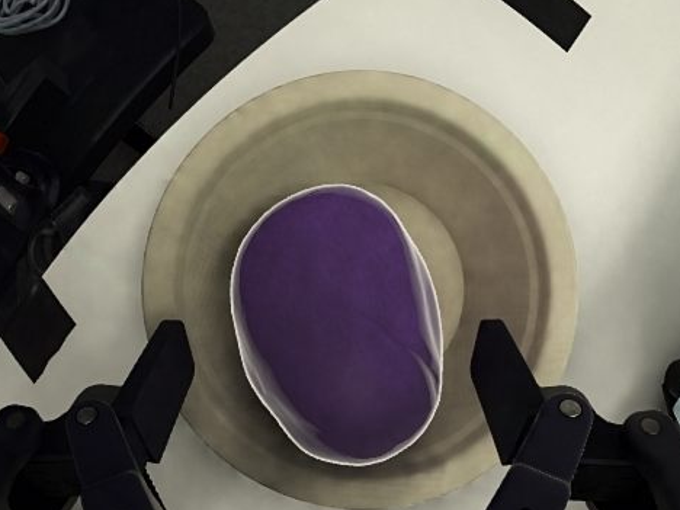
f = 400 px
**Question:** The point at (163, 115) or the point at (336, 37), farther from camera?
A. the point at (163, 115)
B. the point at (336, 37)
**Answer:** A

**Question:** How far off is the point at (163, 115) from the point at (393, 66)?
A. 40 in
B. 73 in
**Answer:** A

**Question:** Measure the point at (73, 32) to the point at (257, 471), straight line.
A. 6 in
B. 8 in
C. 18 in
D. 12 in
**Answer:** D

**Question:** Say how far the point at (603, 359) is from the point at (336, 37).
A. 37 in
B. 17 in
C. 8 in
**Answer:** C

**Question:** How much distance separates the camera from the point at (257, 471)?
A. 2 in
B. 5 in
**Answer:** B

